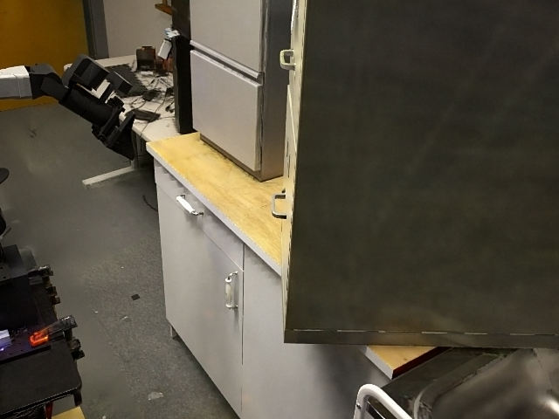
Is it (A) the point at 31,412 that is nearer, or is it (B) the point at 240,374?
(A) the point at 31,412

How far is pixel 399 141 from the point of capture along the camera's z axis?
0.998 meters

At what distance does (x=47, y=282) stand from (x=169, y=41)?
1.193 metres

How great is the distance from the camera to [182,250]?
207.8 centimetres

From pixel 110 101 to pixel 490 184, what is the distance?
2.843ft

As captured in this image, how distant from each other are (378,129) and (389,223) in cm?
18.7

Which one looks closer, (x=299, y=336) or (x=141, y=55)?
(x=299, y=336)

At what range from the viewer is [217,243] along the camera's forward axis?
179.3 cm

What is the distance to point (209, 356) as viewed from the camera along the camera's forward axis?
2.129m

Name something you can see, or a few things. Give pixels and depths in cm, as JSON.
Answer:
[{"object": "white counter cabinet", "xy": [191, 259], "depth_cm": 202.2}, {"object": "dark container", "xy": [149, 57], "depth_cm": 321.0}]

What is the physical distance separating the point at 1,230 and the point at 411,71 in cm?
97.2

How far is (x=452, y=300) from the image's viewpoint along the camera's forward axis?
1.176 m

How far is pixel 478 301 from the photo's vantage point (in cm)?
117.8

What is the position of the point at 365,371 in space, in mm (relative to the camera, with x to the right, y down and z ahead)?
(188, 355, 1302)

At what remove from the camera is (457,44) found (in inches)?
36.06

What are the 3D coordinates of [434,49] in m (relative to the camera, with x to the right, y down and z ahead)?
(0.240, -0.248, 0.919)

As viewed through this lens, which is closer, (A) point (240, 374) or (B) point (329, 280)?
(B) point (329, 280)

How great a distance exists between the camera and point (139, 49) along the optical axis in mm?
3211
